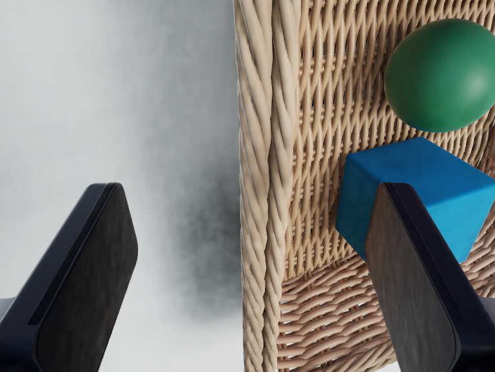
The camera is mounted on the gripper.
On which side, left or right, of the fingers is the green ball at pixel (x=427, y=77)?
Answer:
Right.
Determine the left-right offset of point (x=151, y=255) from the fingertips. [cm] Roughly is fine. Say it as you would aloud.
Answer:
Left five centimetres.
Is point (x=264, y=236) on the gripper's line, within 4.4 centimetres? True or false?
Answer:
True.
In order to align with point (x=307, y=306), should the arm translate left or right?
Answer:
Right.
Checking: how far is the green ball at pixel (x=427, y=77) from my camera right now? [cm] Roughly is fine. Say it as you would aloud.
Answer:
Thirteen centimetres.
